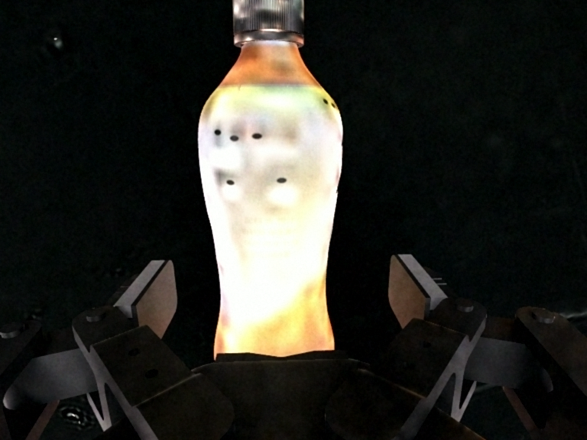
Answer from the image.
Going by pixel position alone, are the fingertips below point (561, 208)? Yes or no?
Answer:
yes
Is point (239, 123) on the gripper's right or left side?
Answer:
left
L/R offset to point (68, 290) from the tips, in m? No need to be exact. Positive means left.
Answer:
0.14
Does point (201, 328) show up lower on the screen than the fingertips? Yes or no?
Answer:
yes
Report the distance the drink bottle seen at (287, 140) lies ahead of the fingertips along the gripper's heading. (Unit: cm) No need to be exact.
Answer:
1
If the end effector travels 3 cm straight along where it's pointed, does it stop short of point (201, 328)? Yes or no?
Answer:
yes
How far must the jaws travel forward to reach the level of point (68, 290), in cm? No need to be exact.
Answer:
8
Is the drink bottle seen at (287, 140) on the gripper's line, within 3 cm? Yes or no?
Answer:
no
